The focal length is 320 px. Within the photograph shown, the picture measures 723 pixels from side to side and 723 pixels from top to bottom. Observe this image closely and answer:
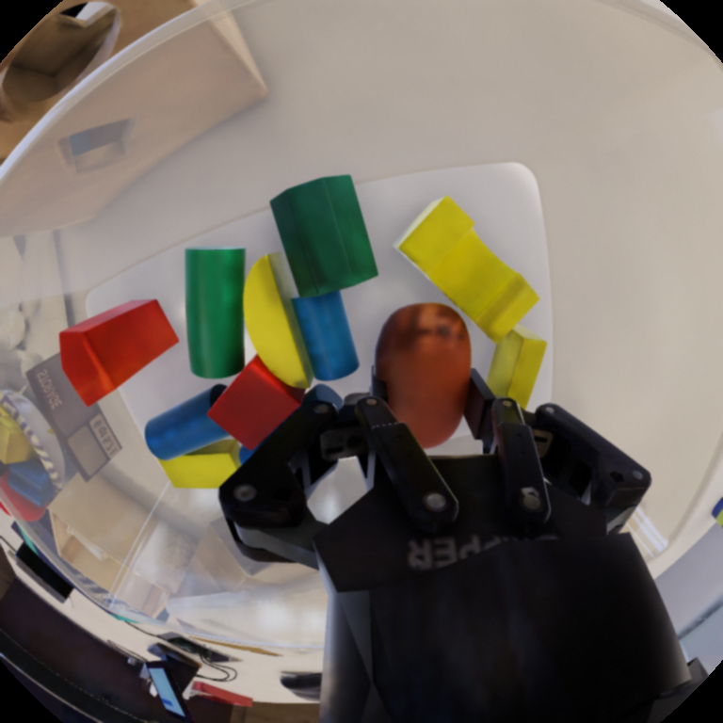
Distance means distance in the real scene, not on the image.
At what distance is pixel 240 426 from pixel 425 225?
0.409 ft

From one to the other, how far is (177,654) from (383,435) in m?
0.920

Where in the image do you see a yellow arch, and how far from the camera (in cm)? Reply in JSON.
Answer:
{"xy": [448, 261], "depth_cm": 13.1}

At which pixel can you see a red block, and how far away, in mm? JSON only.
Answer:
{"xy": [257, 416], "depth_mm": 147}

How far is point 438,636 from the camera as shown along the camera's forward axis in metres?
0.032

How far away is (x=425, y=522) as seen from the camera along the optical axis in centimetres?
6.7

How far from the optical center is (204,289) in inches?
4.91

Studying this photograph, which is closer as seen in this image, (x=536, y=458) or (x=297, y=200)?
(x=536, y=458)

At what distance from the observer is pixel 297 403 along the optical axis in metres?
0.144

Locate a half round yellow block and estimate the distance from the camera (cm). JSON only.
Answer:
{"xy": [277, 329], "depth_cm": 13.5}

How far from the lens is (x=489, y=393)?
0.135m

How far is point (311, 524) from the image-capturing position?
0.255 feet

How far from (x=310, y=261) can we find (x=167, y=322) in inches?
3.95

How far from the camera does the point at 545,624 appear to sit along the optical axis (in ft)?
0.086

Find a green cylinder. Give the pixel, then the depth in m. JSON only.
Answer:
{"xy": [209, 291], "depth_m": 0.126}

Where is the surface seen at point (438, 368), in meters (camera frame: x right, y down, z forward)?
(0.035, 0.003, 0.143)

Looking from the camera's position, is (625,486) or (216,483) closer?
(625,486)

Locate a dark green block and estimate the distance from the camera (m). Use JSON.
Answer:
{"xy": [325, 203], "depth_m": 0.108}

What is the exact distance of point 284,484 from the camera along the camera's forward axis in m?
0.081

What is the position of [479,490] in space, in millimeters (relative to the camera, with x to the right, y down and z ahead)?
(33, 36, 82)

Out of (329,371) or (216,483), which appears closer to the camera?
(329,371)

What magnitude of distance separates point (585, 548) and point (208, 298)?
0.482 feet

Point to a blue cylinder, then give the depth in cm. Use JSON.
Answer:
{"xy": [178, 433], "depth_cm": 15.5}
